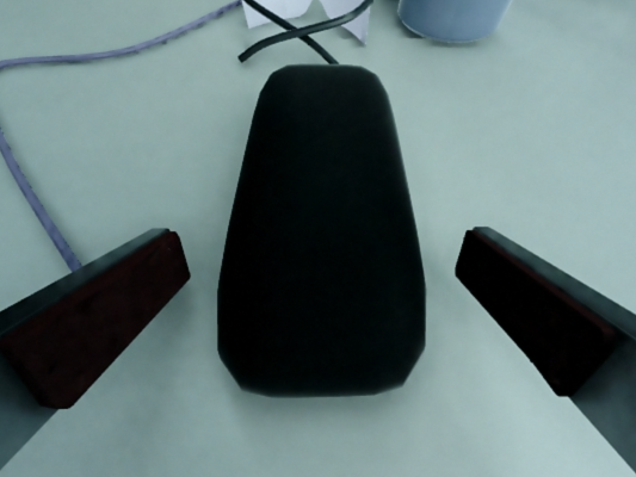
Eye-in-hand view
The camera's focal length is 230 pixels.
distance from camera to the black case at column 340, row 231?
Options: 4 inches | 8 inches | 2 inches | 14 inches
2 inches
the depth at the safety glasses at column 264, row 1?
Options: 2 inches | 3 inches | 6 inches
6 inches
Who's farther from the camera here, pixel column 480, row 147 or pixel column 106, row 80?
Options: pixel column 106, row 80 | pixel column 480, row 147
pixel column 106, row 80
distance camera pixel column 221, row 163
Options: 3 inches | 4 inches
4 inches
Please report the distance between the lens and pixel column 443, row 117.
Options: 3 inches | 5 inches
5 inches
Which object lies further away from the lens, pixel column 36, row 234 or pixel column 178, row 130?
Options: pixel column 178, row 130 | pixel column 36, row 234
pixel column 178, row 130
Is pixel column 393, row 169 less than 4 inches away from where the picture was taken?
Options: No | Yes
Yes
